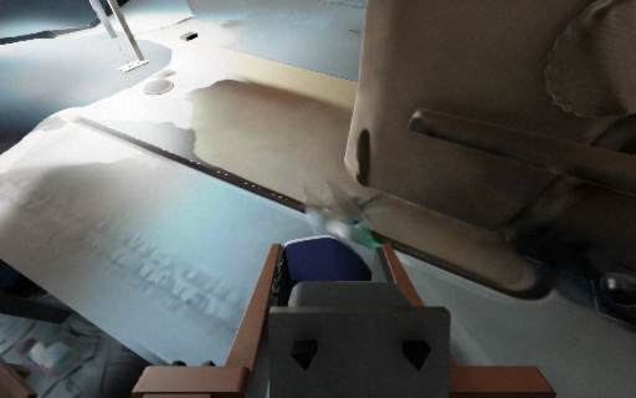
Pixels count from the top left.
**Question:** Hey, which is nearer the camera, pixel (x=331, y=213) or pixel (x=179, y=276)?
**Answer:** pixel (x=179, y=276)

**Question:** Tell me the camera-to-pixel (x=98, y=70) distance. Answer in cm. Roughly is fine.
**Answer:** about 28 centimeters

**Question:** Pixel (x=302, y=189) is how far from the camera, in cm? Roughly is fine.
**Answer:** about 19 centimeters

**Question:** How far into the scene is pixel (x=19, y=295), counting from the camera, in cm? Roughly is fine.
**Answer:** about 62 centimeters

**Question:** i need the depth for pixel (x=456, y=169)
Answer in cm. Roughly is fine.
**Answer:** about 15 centimeters

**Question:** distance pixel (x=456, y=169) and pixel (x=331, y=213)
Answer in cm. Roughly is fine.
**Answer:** about 8 centimeters

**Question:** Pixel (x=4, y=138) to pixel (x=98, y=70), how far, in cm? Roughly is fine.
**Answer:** about 11 centimeters

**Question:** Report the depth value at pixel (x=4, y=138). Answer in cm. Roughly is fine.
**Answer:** about 22 centimeters

